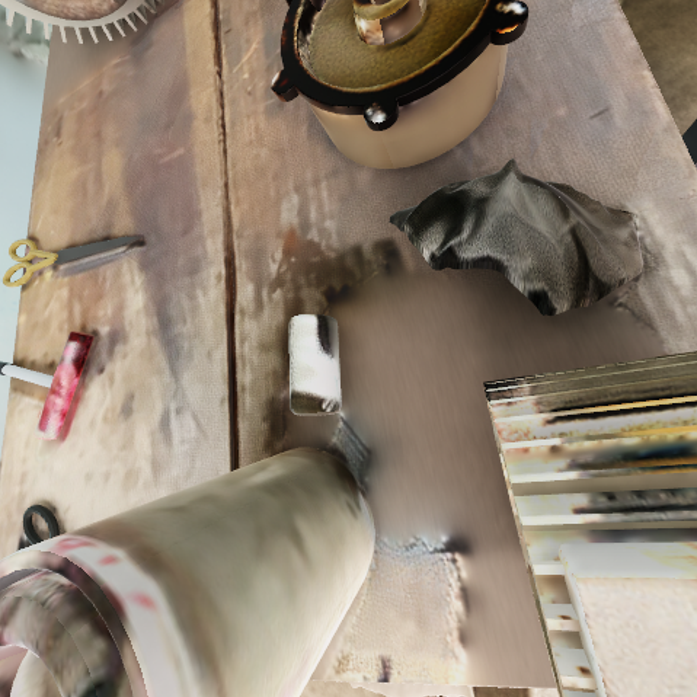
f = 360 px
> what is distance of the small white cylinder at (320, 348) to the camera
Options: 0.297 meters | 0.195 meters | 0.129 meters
0.297 meters
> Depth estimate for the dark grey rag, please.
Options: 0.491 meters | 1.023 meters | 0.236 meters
0.236 meters
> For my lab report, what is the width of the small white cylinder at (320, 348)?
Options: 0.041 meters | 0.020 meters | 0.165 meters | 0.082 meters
0.041 meters
